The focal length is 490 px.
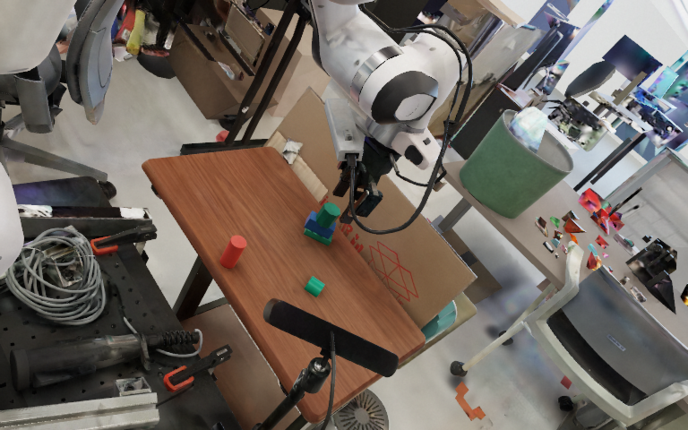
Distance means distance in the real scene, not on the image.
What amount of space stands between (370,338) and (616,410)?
127.6 centimetres

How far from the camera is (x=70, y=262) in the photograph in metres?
0.75

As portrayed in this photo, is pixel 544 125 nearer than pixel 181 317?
No

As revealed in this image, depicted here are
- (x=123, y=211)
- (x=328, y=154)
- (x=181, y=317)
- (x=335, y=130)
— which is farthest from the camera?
(x=181, y=317)

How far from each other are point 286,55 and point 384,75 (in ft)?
5.05

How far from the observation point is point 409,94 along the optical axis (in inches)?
24.90

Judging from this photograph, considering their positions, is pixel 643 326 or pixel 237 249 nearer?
pixel 237 249

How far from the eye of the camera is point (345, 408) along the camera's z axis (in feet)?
5.59

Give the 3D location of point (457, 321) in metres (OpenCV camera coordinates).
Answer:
(0.309, 0.290, 1.342)

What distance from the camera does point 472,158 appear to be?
2.00 meters

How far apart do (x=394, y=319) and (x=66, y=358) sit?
1.965 ft

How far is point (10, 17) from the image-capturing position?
11.26 inches

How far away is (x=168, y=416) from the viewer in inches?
28.07

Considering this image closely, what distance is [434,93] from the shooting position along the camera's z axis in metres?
0.67

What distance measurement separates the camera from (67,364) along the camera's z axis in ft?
2.12

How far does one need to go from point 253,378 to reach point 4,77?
1071 mm

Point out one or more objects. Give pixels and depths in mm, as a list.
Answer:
- green block (332, 215): 1014 mm
- coiled grey cable (15, 287): 674 mm
- grey chair (610, 336): 1717 mm
- green bin (499, 181): 1914 mm

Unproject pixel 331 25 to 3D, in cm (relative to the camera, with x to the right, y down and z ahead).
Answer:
(-1.7, -24.6, 63.9)
